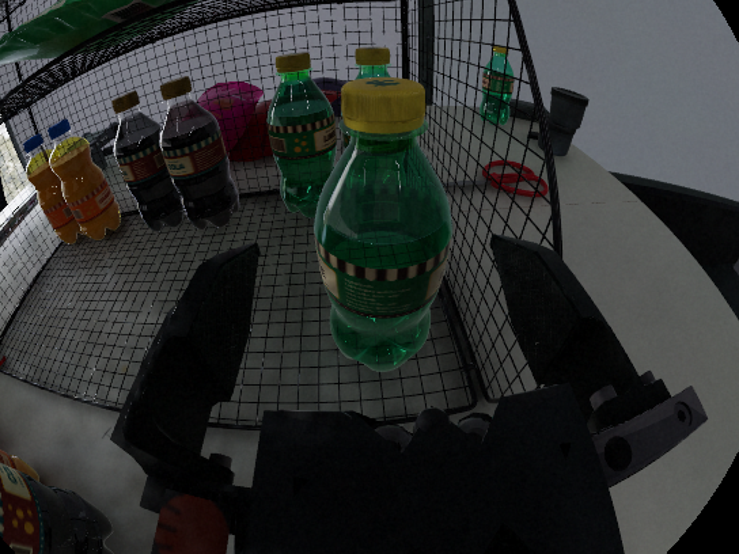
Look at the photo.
the orange juice bottle seen at (95, 204)/the green soda bottle seen at (366, 274) closer to camera: the green soda bottle
the green soda bottle seen at (366, 274) aperture needed: 5 cm
the cola bottle seen at (204, 156) depth estimate: 25 cm
